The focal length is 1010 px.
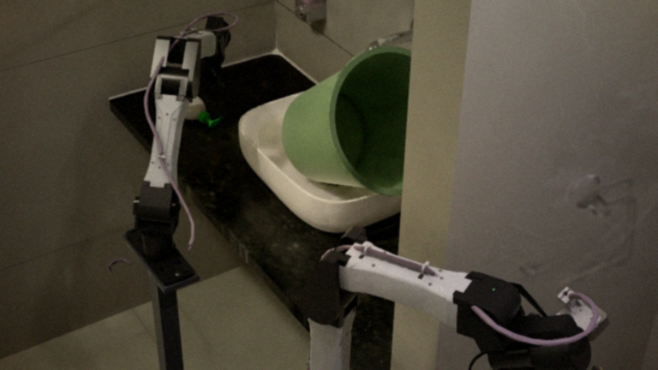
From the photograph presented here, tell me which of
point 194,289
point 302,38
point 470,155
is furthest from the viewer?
point 194,289

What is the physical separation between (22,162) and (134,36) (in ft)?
1.446

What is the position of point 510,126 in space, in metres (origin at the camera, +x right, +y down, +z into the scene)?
(0.248, -0.080, 1.383)

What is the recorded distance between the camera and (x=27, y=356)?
9.643 feet

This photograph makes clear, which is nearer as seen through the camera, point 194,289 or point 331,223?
point 331,223

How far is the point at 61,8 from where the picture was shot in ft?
8.155

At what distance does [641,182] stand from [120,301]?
186.1 centimetres

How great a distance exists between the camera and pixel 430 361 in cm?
158.5

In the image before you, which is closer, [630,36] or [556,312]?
[630,36]

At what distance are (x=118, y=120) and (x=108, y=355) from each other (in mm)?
707

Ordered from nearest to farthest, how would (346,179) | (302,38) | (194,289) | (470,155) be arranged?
(470,155)
(346,179)
(302,38)
(194,289)

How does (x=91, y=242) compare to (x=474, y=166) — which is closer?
(x=474, y=166)

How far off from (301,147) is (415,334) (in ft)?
2.289

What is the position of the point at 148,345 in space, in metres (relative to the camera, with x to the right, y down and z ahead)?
(-0.532, 0.474, 2.982)

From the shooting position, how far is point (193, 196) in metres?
2.359

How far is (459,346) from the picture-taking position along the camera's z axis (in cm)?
159.0

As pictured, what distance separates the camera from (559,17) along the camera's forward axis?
1326mm

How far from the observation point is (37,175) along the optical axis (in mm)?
2686

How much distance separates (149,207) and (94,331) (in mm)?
1106

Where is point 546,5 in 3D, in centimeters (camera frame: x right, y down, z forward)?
(27.9, -23.1, 129.9)

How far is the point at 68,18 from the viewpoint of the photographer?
2508 mm

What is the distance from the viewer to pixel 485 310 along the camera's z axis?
1.299 metres

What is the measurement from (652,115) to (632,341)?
1.772 feet
